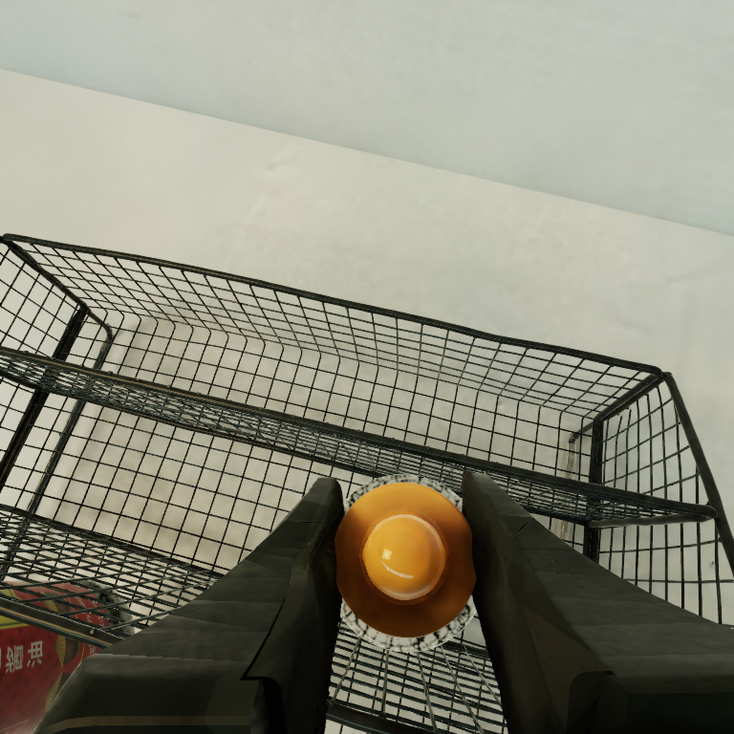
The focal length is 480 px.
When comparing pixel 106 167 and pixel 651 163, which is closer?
pixel 651 163

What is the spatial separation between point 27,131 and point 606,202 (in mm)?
536

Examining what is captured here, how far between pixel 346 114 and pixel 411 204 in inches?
3.61

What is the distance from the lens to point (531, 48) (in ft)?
1.013

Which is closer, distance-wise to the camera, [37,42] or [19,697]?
[19,697]

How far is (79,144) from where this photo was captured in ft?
1.499

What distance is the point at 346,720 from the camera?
112mm

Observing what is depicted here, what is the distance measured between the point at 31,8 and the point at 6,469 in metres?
0.397

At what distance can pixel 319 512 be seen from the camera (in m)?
0.096

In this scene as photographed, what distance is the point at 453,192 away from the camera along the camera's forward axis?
41.4cm

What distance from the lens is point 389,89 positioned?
37.0 cm

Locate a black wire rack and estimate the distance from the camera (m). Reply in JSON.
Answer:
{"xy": [593, 543], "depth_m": 0.264}

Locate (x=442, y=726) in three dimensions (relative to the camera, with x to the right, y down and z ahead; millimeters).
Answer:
(42, 203, 273)

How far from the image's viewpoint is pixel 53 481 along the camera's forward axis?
337mm

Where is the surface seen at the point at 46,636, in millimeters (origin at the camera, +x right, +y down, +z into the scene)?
(-121, 101, 182)

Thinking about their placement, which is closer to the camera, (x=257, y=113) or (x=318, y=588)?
(x=318, y=588)

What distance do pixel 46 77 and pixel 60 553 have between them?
1.665ft

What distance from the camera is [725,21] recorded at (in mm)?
263
